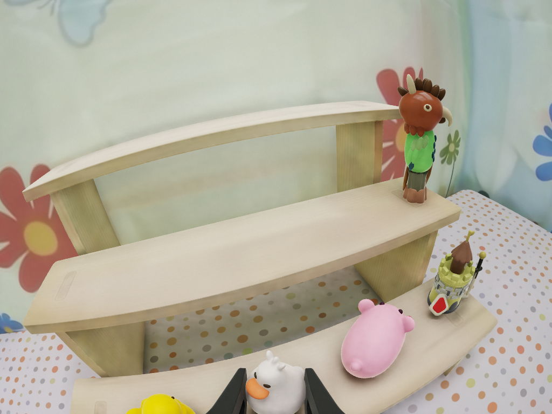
tool-frame planar TCP move to the pink pig figurine at (361, 351): 4.1 cm right and 0.8 cm up
the castle tower figurine at (453, 269) left-right relation to gripper: Right
gripper advance to level with the pink pig figurine at (361, 351): 0.6 cm
fingertip-to-bird figurine at (415, 101) distance: 16.8 cm
Wrist image vertical direction from the gripper axis for the castle tower figurine at (453, 269): Up
the castle tower figurine at (453, 269) distance along gripper axis: 4.1 cm
